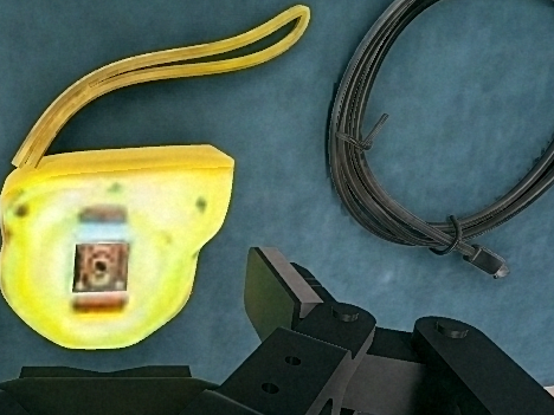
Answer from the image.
Find the depth of the yellow tape measure at (143, 214). [cm]
14.8

How far is it from the yellow tape measure at (143, 214) over to the surface at (49, 298), in cm?
4.2

Which one's nearer, the surface at (498, 355) or the surface at (85, 54)?
surface at (498, 355)

What's the camera's distance to the surface at (49, 298), in cm?
14.2

Guess how far the surface at (294, 382) is from the lens. [cm]
7.8

Could you figure out which of the surface at (79, 316) and the surface at (182, 80) is farther away?
surface at (182, 80)

